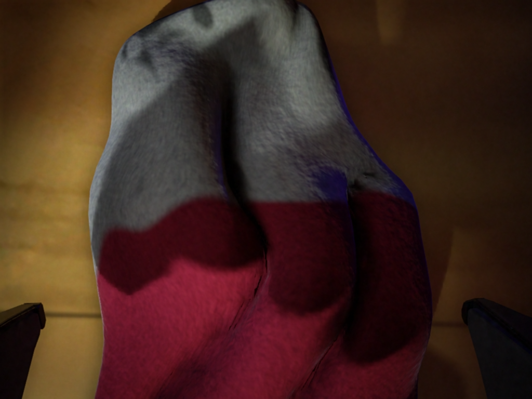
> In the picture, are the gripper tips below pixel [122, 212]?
Yes.
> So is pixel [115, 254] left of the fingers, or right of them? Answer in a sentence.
With respect to the fingers, pixel [115, 254] is located on the left.
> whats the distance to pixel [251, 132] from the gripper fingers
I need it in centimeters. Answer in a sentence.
Distance from the claw tips to pixel [251, 132] is estimated at 3.5 cm.
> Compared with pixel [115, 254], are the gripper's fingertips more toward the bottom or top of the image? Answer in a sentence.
The gripper's fingertips are nearer the bottom of the image than pixel [115, 254].
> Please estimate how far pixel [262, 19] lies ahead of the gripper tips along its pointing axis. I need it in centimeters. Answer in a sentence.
Ignoring sideways offset, pixel [262, 19] is ahead of the fingertips along the gripper's axis by 3.5 cm.
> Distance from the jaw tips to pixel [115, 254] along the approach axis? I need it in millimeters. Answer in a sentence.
The gripper's remaining advance to be level with pixel [115, 254] is 14 mm.
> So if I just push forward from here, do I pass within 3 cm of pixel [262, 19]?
No.
